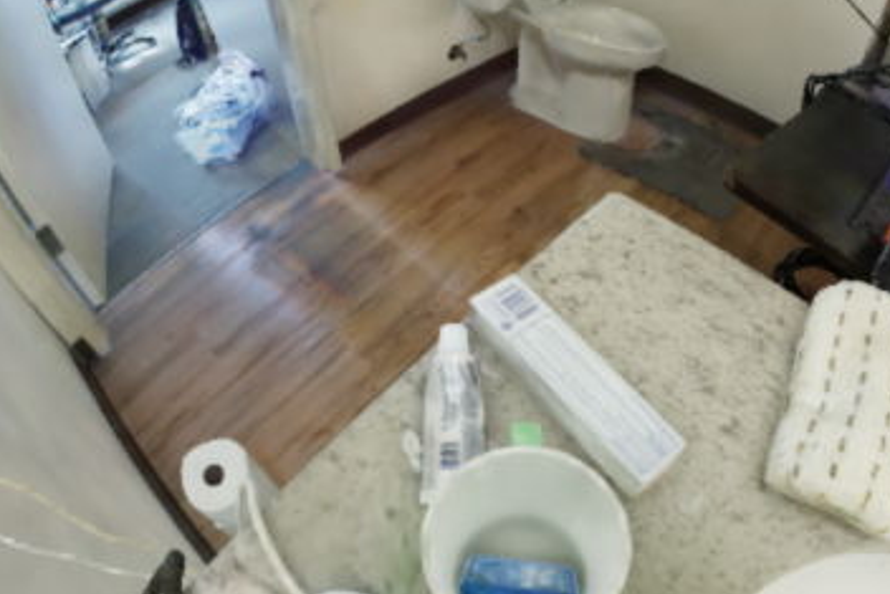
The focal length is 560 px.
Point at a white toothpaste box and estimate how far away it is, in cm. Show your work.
Pixel: (635, 423)
Edges: (545, 406), (598, 356)
Size in the image = sqrt((598 - 545)**2 + (406 - 356)**2) = 73 px
True size ~ 4.0 cm
Depth = focal length * true size / size in the image = 560 * 4.0 / 73 = 30.7 cm
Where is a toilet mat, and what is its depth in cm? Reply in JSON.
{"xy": [671, 163], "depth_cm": 179.1}
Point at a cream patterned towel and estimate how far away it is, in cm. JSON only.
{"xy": [853, 367], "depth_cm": 29.9}
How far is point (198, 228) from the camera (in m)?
1.58
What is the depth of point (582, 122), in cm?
182.0
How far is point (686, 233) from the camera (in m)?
0.40
